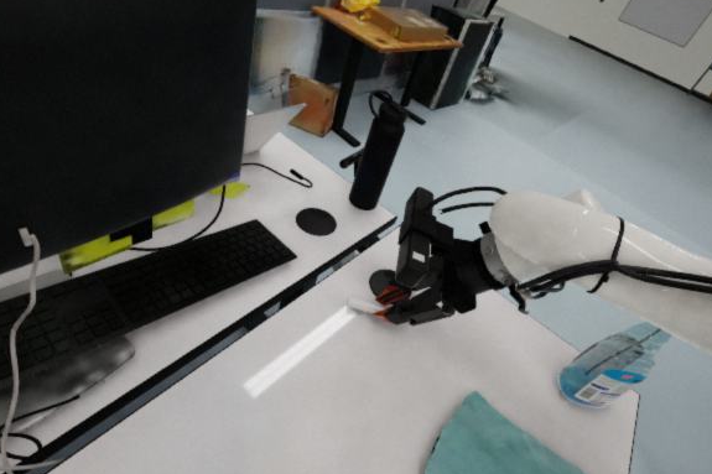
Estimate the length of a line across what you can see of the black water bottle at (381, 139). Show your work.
Actual span ~ 27.2 cm
Opposite edges: (367, 210), (391, 94)
Apparent span = sqrt((391 - 367)**2 + (210 - 94)**2) = 118 px
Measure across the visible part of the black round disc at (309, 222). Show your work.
Actual span ~ 9.1 cm
Opposite edges: (295, 222), (336, 222)
Apparent span = 336 - 295 = 41 px
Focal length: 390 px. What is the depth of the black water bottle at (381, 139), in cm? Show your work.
Depth = focal length * actual span / apparent span = 390 * 27.2 / 118 = 89.9 cm
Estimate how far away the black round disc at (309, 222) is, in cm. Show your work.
Depth = focal length * actual span / apparent span = 390 * 9.1 / 41 = 86.6 cm
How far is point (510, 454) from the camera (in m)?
0.580
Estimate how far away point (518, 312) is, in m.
0.850
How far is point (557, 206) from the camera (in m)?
0.429
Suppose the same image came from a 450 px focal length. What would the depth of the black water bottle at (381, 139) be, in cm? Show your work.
Depth = focal length * actual span / apparent span = 450 * 27.2 / 118 = 103.7 cm
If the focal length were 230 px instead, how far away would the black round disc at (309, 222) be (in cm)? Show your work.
Depth = focal length * actual span / apparent span = 230 * 9.1 / 41 = 51.0 cm
